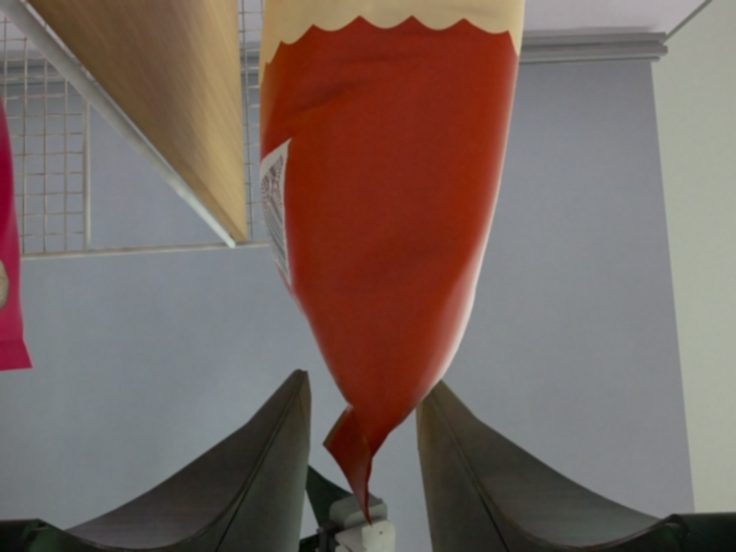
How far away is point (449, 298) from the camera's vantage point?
0.370 feet

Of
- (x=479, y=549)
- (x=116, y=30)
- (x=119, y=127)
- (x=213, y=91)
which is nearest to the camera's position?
(x=479, y=549)

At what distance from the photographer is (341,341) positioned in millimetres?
107

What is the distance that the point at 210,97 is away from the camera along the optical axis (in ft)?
0.96

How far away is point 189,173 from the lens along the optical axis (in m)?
0.25

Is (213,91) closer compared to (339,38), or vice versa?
(339,38)

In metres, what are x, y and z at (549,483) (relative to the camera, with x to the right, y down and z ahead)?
(0.023, 0.026, 0.080)

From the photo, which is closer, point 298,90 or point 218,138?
point 298,90

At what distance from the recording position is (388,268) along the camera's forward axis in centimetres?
11.2

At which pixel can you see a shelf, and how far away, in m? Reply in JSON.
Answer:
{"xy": [180, 44], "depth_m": 0.239}

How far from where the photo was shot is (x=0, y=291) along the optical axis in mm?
295

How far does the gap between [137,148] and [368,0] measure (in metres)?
0.12

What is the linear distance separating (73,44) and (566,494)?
0.14m

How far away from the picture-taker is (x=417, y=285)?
11.1 cm

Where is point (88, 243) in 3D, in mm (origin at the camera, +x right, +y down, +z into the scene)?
(-174, -20, 389)

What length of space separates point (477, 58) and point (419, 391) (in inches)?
2.55

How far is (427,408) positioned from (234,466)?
0.04m

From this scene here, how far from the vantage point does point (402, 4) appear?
0.403 ft
